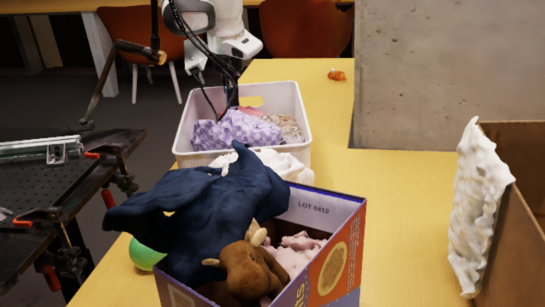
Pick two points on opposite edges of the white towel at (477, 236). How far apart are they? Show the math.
Real size ≈ 24.4 cm
Endpoints: (471, 298), (488, 140)
Size in the image = √((488 − 471)² + (298 − 140)²) = 159 px
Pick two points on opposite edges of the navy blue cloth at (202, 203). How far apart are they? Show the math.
Real size ≈ 18.7 cm
Endpoints: (160, 252), (250, 149)
Size in the image = √((250 − 160)² + (252 − 149)²) = 137 px
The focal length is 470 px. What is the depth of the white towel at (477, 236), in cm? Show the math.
Depth = focal length × real size ÷ size in the image = 470 × 24.4 ÷ 159 = 72.1 cm
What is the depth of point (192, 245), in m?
0.544
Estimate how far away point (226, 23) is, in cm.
104.0
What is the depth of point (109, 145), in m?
1.092
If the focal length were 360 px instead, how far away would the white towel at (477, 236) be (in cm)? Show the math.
Depth = focal length × real size ÷ size in the image = 360 × 24.4 ÷ 159 = 55.2 cm
